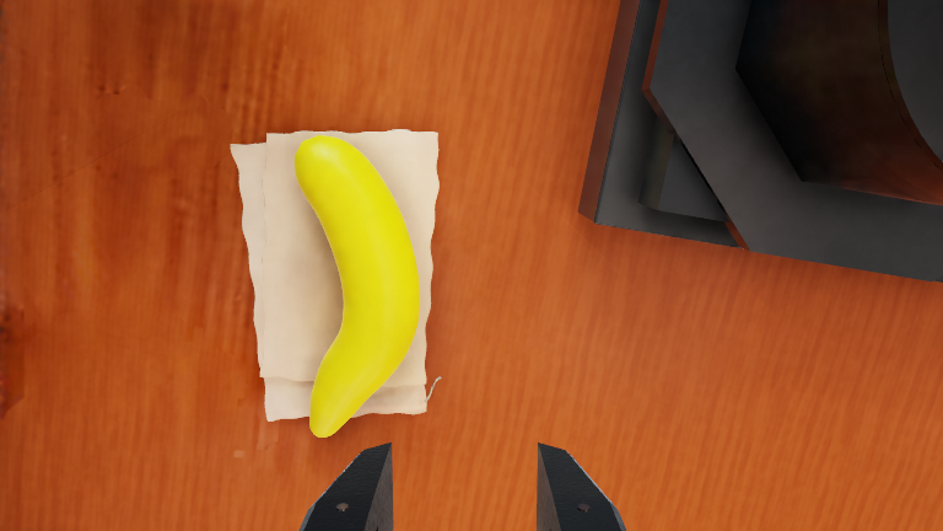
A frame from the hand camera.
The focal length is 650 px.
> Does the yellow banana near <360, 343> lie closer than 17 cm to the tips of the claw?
yes
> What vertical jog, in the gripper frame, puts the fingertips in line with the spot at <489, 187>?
up by 7.7 cm
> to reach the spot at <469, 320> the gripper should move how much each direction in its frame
right by 0.1 cm; up by 2.1 cm; forward by 10.4 cm
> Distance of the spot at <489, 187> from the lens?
roughly 26.8 cm
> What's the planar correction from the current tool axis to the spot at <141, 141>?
left by 12.9 cm; up by 9.5 cm
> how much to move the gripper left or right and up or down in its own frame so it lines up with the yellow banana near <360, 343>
left by 4.0 cm; up by 2.0 cm
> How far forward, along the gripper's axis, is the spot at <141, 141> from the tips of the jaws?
roughly 9.7 cm
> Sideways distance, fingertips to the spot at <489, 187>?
right by 0.9 cm
